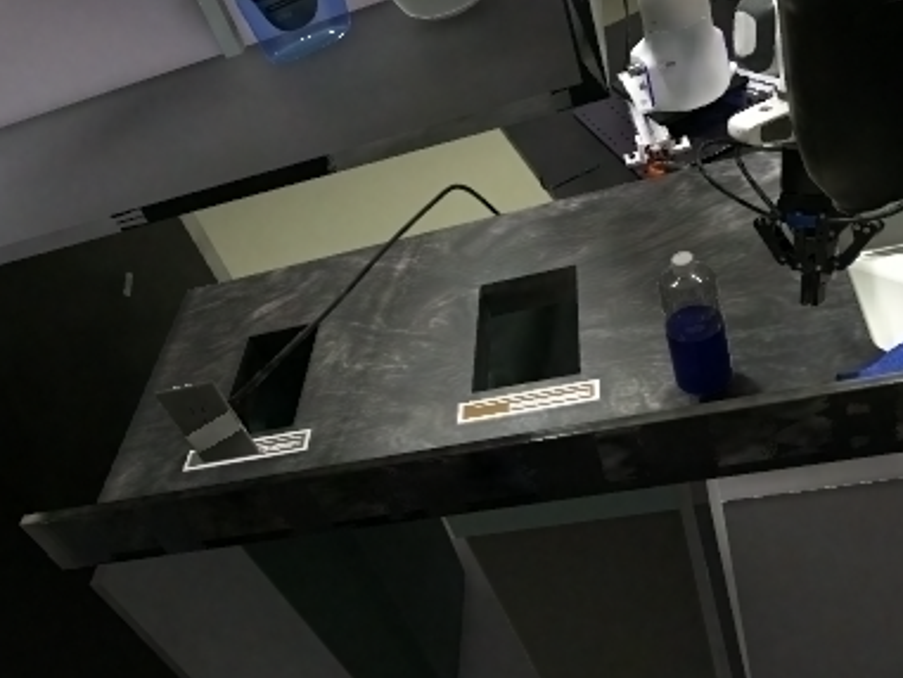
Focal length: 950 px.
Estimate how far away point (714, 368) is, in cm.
107.2
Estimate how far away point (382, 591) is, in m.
1.527
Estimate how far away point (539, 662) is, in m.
1.469
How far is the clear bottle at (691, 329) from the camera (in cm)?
101.3
